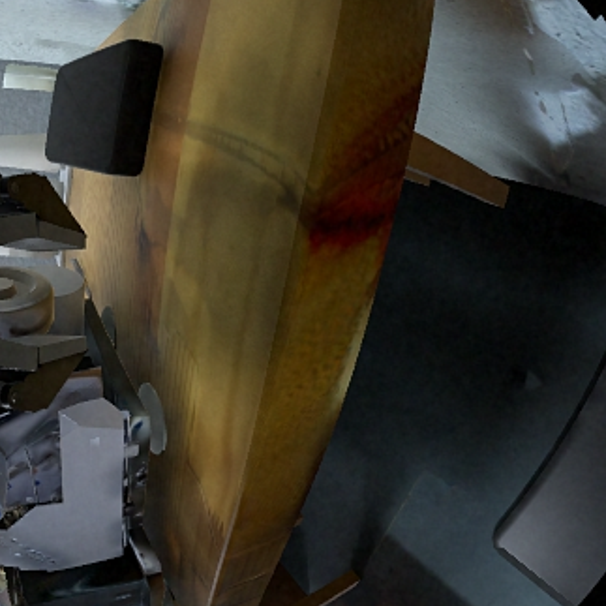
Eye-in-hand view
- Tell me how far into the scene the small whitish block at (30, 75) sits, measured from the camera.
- Roughly 30.5 cm from the viewpoint.
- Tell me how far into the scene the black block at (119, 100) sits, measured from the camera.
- Roughly 17.8 cm from the viewpoint.
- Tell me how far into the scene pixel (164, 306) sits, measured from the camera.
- Roughly 18.4 cm from the viewpoint.
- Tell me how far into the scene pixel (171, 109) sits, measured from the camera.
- Roughly 17.3 cm from the viewpoint.
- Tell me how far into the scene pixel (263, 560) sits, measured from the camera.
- Roughly 17.4 cm from the viewpoint.
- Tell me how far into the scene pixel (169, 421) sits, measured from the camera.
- Roughly 18.6 cm from the viewpoint.
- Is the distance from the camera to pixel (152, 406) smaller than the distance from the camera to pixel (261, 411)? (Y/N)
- N
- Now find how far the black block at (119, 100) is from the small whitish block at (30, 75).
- 26.7 cm
